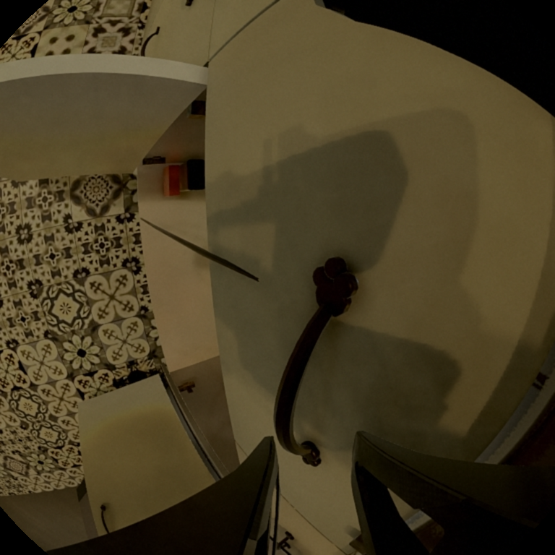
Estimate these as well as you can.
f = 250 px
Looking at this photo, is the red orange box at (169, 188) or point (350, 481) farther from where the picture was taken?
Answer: red orange box at (169, 188)
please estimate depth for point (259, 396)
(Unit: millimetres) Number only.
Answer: 169
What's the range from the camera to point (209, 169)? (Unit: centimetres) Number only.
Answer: 16
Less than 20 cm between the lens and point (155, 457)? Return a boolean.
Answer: False
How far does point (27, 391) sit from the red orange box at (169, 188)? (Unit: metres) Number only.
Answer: 1.06
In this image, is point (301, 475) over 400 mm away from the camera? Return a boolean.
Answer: False
